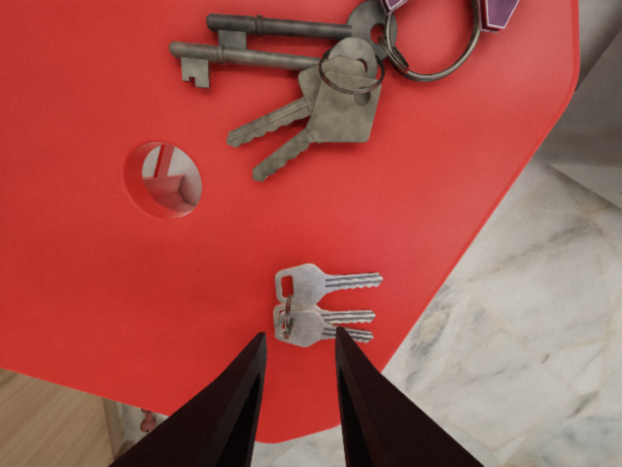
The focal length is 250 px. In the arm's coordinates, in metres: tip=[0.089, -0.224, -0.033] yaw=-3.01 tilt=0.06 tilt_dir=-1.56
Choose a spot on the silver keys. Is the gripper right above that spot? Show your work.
Silver keys: at (299, 318)
Going straight down, the gripper lands at: (301, 320)
Error right in the image ~ -0.001 m
Error up in the image ~ 0.001 m
Image right, in the arm's axes = (cos(yaw), sin(yaw)) = (cos(-3.01), sin(-3.01)) = (-0.991, -0.131)
Image up, in the arm's axes = (-sin(yaw), cos(yaw)) = (0.131, -0.991)
Move = error right * image right + error up * image up = -0.001 * (-0.991, -0.131) + 0.001 * (0.131, -0.991) = (0.001, -0.001) m
New position = tip + move = (0.089, -0.224) + (0.001, -0.001) = (0.090, -0.225) m
Distance to move = sqrt(0.001**2 + (-0.001)**2) = 0.001 m
Lined up (within 0.02 m)? 0.001 < 0.02, so yes
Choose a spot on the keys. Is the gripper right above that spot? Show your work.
Keys: at (322, 82)
Going straight down, the gripper lands at: (301, 320)
Error right in the image ~ 0.007 m
Error up in the image ~ 0.101 m
Image right, in the arm's axes = (cos(yaw), sin(yaw)) = (cos(-3.01), sin(-3.01)) = (-0.991, -0.131)
Image up, in the arm's axes = (-sin(yaw), cos(yaw)) = (0.131, -0.991)
Move = error right * image right + error up * image up = 0.007 * (-0.991, -0.131) + 0.101 * (0.131, -0.991) = (0.006, -0.101) m
New position = tip + move = (0.089, -0.224) + (0.006, -0.101) = (0.095, -0.325) m
Distance to move = sqrt(0.006**2 + (-0.101)**2) = 0.101 m
Lined up (within 0.02 m)? 0.101 >= 0.02, so no
